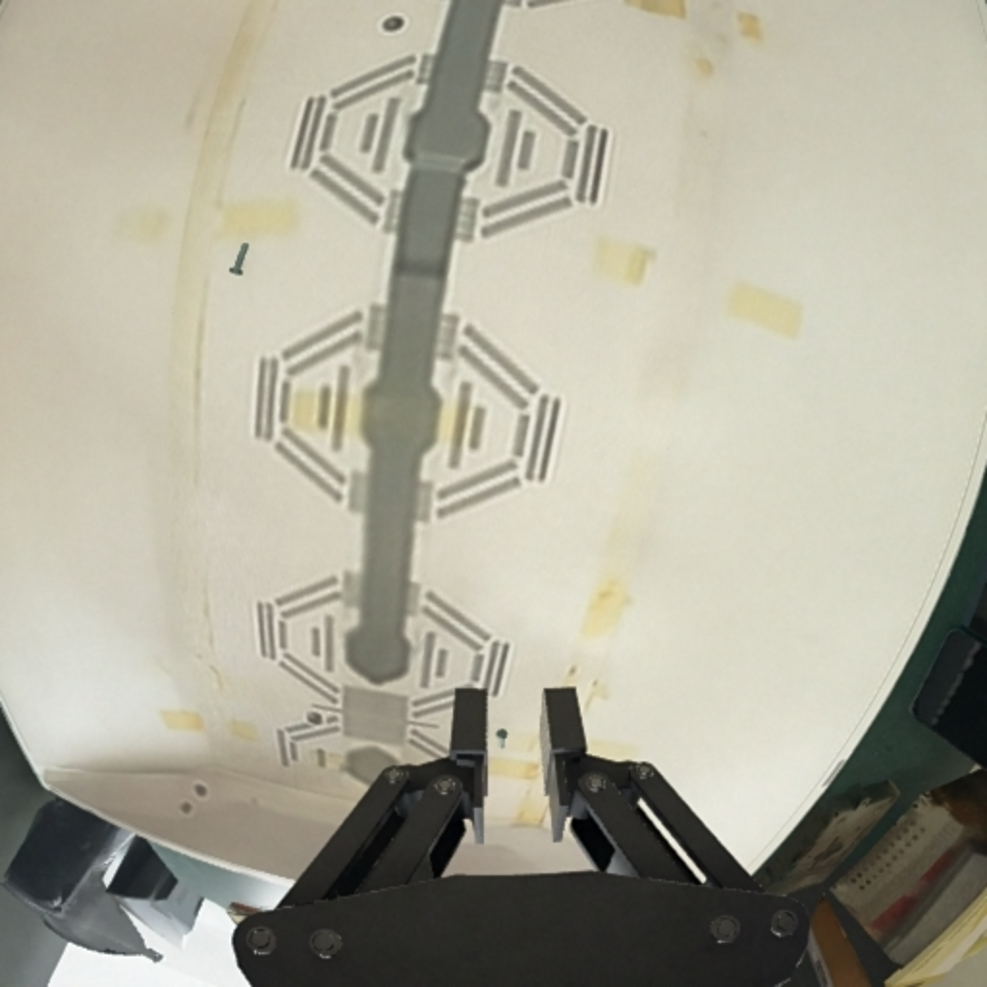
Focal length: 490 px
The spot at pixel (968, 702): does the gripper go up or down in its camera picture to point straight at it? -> down
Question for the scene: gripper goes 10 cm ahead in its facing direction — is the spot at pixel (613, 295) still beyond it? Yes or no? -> no
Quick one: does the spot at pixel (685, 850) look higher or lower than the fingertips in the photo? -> lower
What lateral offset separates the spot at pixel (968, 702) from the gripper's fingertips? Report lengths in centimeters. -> 29.0 cm right
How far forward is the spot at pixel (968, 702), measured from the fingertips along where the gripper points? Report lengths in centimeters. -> approximately 3.7 cm
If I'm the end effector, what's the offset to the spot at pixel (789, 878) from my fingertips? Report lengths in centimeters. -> 23.7 cm right, 29.8 cm down, 4.7 cm forward
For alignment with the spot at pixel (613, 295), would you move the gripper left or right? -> right
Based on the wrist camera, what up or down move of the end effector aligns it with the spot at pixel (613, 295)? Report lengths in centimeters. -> 9.7 cm up
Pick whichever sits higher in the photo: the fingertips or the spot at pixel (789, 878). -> the fingertips
